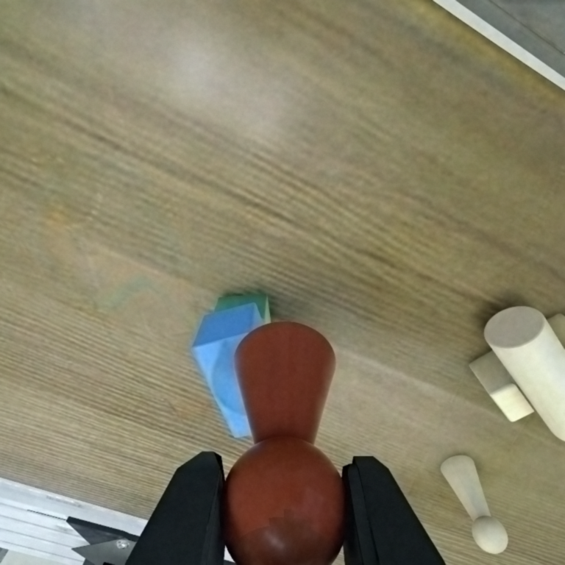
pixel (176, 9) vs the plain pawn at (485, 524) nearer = Pixel (176, 9).
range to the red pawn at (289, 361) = 12.0 cm.
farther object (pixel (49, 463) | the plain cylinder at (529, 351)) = Pixel (49, 463).
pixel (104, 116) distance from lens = 17.5 cm.
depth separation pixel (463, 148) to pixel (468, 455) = 9.7 cm.
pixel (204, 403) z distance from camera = 25.5 cm.
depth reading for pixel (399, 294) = 21.6 cm.
